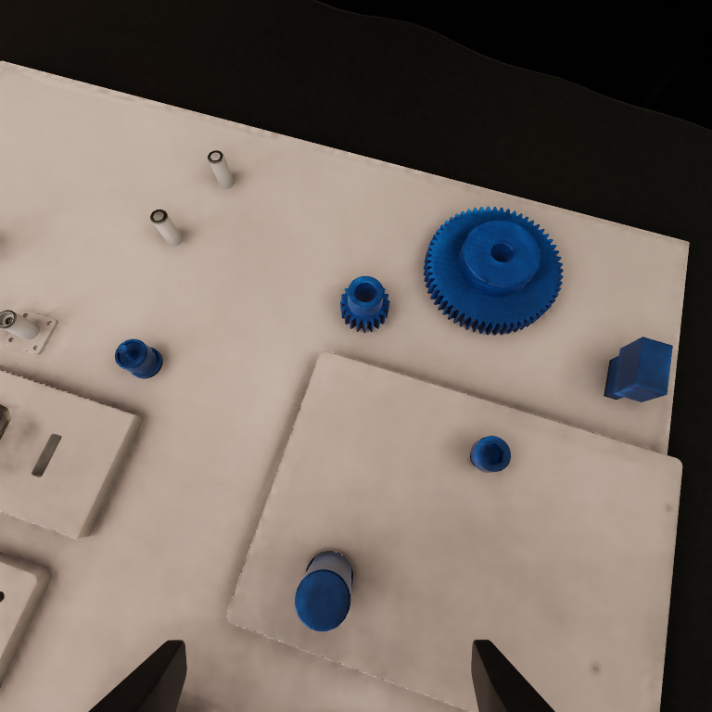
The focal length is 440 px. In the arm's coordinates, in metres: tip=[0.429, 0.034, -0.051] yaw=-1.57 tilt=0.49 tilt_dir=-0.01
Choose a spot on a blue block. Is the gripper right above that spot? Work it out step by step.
Blue block: pixel (638, 375)
Spot straight below the gripper: (336, 608)
Error right in the picture ≈ 0.116 m
Error up in the picture ≈ 0.083 m
Picture right, in the arm's axes = (cos(yaw), sin(yaw)) = (cos(-1.57), sin(-1.57)) = (0.001, -1.000)
Picture up, in the arm's axes = (-sin(yaw), cos(yaw)) = (1.000, 0.001)
Move = error right × picture right + error up × picture up = 0.116 × (0.001, -1.000) + 0.083 × (1.000, 0.001) = (0.083, -0.116) m
Target = tip + move = (0.429, 0.034) + (0.083, -0.116) = (0.512, -0.082) m
Length of the move = √(0.083² + (-0.116)²) = 0.143 m
Lined up (within 0.02 m)? 0.143 ≥ 0.02, so no
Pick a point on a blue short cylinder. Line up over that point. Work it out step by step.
Blue short cylinder: pixel (319, 591)
Spot straight below the gripper: (336, 608)
Error right in the picture ≈ -0.004 m
Error up in the picture ≈ 0.013 m
Picture right, in the arm's axes = (cos(yaw), sin(yaw)) = (cos(-1.57), sin(-1.57)) = (0.001, -1.000)
Picture up, in the arm's axes = (-sin(yaw), cos(yaw)) = (1.000, 0.001)
Move = error right × picture right + error up × picture up = -0.004 × (0.001, -1.000) + 0.013 × (1.000, 0.001) = (0.013, 0.004) m
Target = tip + move = (0.429, 0.034) + (0.013, 0.004) = (0.442, 0.038) m
Length of the move = √(0.013² + 0.004²) = 0.014 m
Lined up before moving (within 0.02 m)? 0.014 < 0.02, so yes
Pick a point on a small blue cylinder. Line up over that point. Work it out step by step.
Small blue cylinder: pixel (486, 461)
Spot straight below the gripper: (336, 608)
Error right in the picture ≈ 0.053 m
Error up in the picture ≈ 0.050 m
Picture right, in the arm's axes = (cos(yaw), sin(yaw)) = (cos(-1.57), sin(-1.57)) = (0.001, -1.000)
Picture up, in the arm's axes = (-sin(yaw), cos(yaw)) = (1.000, 0.001)
Move = error right × picture right + error up × picture up = 0.053 × (0.001, -1.000) + 0.050 × (1.000, 0.001) = (0.050, -0.053) m
Target = tip + move = (0.429, 0.034) + (0.050, -0.053) = (0.479, -0.019) m
Length of the move = √(0.050² + (-0.053)²) = 0.073 m
Lined up before moving (within 0.02 m)? 0.073 ≥ 0.02, so no
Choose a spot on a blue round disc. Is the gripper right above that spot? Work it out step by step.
Blue round disc: pixel (524, 275)
Spot straight below the gripper: (336, 608)
Error right in the picture ≈ 0.079 m
Error up in the picture ≈ 0.128 m
Picture right, in the arm's axes = (cos(yaw), sin(yaw)) = (cos(-1.57), sin(-1.57)) = (0.001, -1.000)
Picture up, in the arm's axes = (-sin(yaw), cos(yaw)) = (1.000, 0.001)
Move = error right × picture right + error up × picture up = 0.079 × (0.001, -1.000) + 0.128 × (1.000, 0.001) = (0.128, -0.079) m
Target = tip + move = (0.429, 0.034) + (0.128, -0.079) = (0.557, -0.045) m
Length of the move = √(0.128² + (-0.079)²) = 0.150 m
Lined up (within 0.02 m)? 0.150 ≥ 0.02, so no
